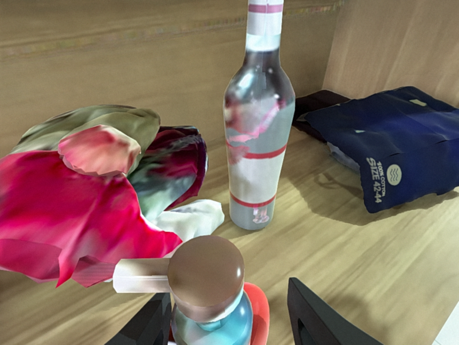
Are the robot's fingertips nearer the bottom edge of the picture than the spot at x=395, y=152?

yes

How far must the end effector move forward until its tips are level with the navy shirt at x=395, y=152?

around 25.9 centimeters

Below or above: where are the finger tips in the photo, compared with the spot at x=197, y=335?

above

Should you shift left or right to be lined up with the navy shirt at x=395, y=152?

right

